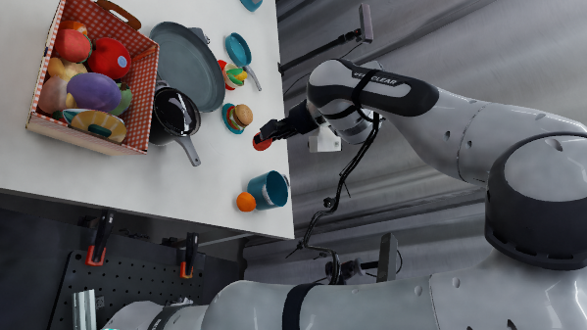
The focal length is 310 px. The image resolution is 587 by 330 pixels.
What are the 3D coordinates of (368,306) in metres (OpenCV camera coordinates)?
(0.075, 0.142, 0.305)

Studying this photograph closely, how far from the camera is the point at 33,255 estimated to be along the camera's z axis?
0.496 meters

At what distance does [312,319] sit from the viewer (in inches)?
12.15

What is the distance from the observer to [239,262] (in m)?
1.888

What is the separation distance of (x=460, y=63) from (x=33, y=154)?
1.613m

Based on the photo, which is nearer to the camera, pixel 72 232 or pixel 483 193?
pixel 72 232

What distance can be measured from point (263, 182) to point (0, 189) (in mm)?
566

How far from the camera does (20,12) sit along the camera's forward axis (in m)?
0.550

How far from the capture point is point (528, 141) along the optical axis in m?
0.279

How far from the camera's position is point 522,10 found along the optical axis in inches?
54.64

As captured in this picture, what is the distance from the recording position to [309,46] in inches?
81.96

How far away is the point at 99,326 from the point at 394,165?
1.321m

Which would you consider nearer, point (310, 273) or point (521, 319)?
point (521, 319)

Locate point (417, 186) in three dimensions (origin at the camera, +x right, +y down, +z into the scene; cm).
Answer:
(56.0, 9.9, 140.3)

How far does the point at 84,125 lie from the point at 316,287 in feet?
1.402

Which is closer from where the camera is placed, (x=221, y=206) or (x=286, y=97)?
(x=221, y=206)

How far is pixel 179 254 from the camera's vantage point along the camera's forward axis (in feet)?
2.385
